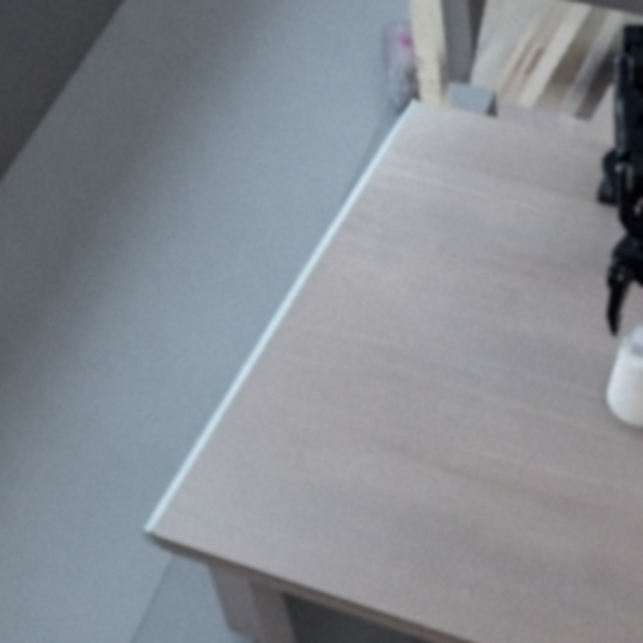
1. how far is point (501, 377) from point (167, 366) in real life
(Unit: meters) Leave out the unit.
0.47
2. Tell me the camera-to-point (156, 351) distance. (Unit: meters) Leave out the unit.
2.13
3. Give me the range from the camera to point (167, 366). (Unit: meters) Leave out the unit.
2.12
